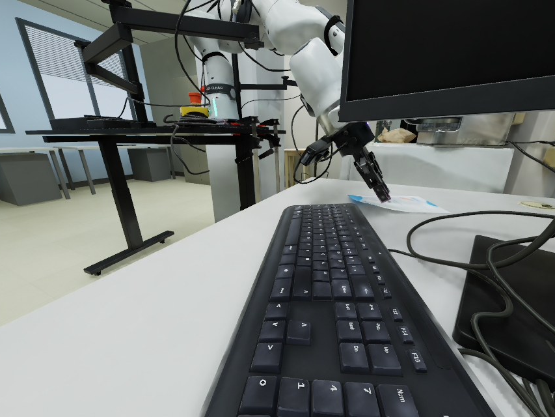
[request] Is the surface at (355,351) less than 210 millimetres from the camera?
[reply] Yes.
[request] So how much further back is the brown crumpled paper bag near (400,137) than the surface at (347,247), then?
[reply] 703 millimetres.
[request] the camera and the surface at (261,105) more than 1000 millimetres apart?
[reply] Yes.
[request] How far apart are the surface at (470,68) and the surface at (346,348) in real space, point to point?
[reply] 248 millimetres.
